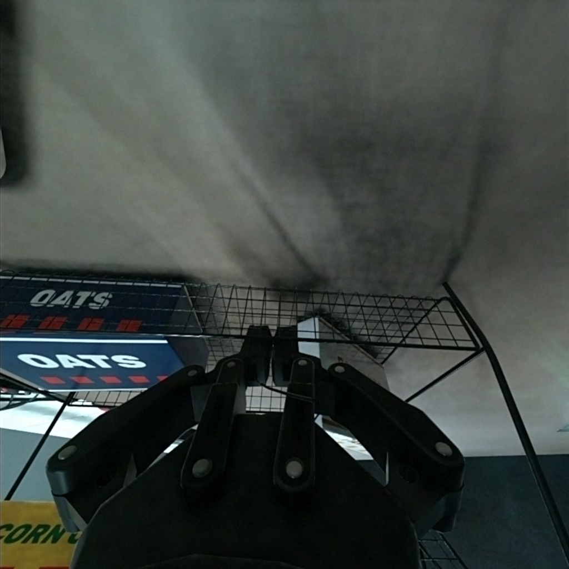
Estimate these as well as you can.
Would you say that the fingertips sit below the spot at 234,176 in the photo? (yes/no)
Yes.
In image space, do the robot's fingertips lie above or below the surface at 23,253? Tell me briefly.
In the frame, the robot's fingertips are below the surface at 23,253.
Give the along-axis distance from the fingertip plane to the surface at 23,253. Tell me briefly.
0.8 inches in the pointing direction.
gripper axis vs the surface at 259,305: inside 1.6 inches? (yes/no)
Yes.
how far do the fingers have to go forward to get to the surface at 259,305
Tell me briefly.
Close to 2.2 inches.
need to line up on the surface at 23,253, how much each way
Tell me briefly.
8.1 inches left and 2.5 inches up should do it.
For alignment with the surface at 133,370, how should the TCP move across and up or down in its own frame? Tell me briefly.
5.0 inches left and 1.5 inches down, then it's aligned.
